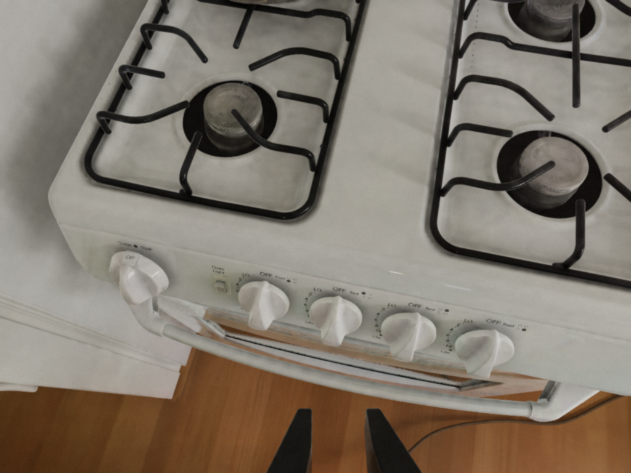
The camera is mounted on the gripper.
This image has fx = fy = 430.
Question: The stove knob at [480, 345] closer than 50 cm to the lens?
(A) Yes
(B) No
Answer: A

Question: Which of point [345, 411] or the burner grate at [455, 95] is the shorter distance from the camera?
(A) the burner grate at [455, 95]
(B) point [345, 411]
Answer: A

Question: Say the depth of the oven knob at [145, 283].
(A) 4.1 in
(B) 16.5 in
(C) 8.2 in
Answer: B

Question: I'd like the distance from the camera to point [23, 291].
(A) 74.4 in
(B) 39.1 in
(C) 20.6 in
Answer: C

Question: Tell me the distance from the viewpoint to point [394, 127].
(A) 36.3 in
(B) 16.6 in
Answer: B

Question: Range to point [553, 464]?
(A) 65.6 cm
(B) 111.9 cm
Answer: B

